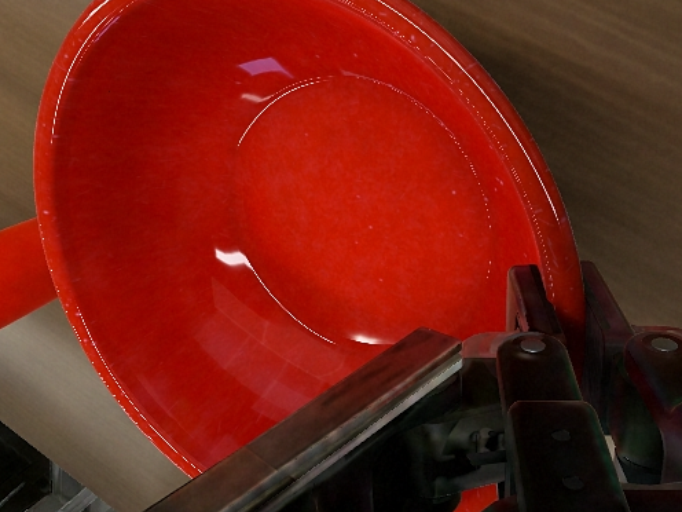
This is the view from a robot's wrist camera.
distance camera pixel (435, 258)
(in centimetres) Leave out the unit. 21.0
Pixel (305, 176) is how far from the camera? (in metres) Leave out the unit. 0.222
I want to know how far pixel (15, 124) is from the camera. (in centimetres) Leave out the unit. 34.8
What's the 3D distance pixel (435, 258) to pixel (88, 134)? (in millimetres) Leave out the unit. 104
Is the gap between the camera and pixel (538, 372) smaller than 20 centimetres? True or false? True.
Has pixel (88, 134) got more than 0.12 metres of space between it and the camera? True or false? True.
